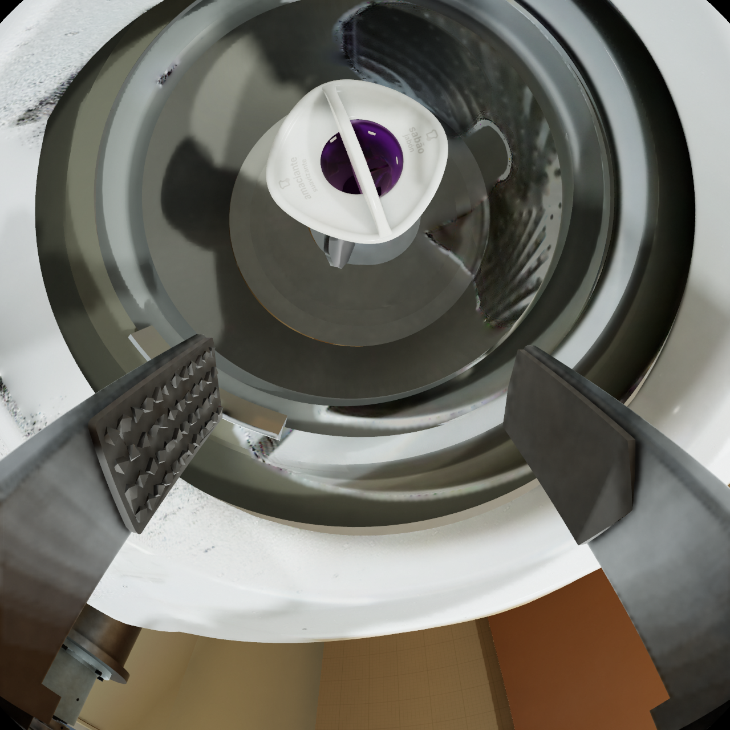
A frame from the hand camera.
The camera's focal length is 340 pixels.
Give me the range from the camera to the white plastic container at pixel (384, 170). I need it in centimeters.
about 27.1 centimeters
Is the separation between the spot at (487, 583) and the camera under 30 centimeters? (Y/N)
Y
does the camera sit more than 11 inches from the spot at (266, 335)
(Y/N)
Y
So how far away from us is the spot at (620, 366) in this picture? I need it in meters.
about 0.212 meters
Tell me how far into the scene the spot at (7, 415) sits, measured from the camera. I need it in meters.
about 0.131 meters
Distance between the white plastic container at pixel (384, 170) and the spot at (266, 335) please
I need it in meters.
about 0.343 meters
